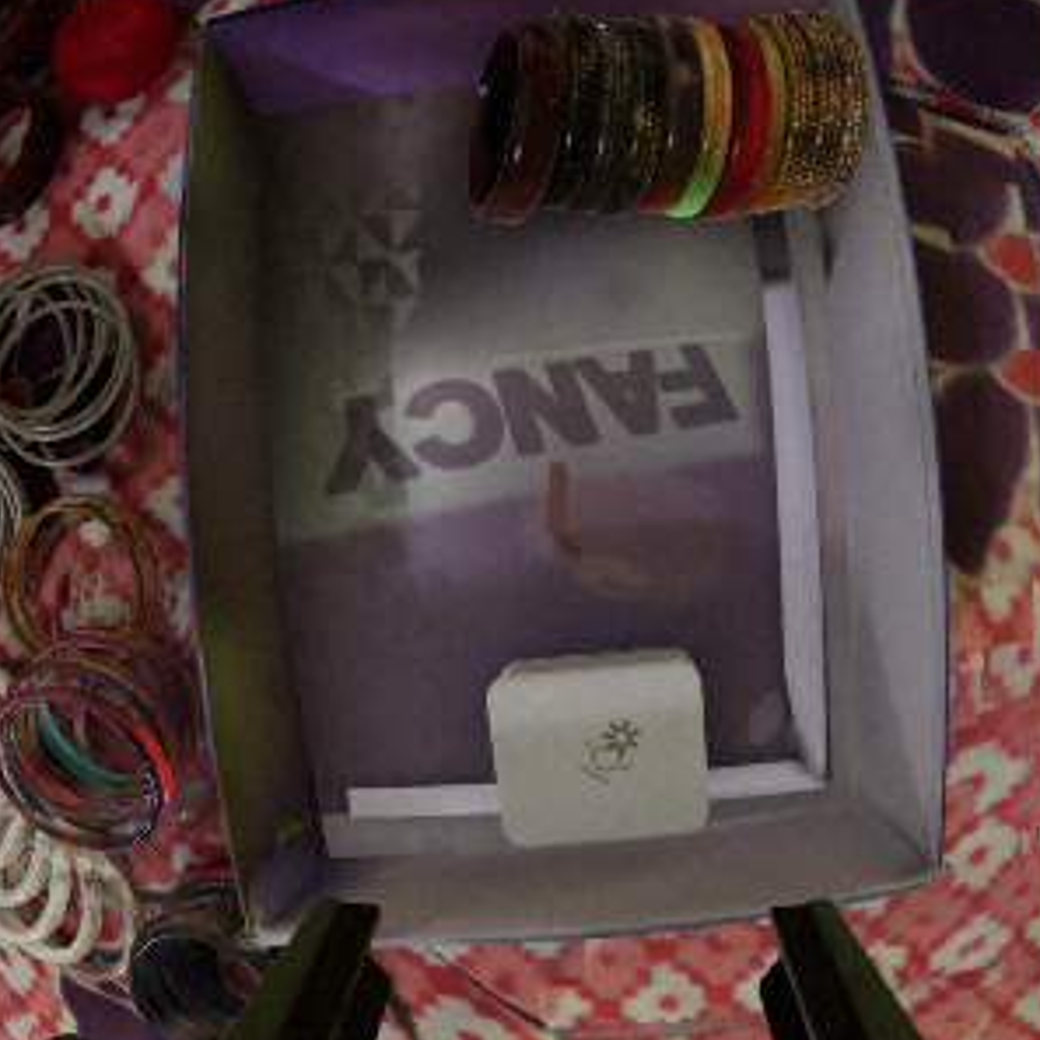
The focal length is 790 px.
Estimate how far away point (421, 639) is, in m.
0.26
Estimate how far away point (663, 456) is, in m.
0.26
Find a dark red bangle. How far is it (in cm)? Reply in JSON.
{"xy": [488, 162], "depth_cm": 24.3}
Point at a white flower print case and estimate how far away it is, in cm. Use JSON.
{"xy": [611, 782], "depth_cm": 23.4}
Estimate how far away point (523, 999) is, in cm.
27.6
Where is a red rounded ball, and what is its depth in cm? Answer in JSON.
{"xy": [124, 26], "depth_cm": 21.0}
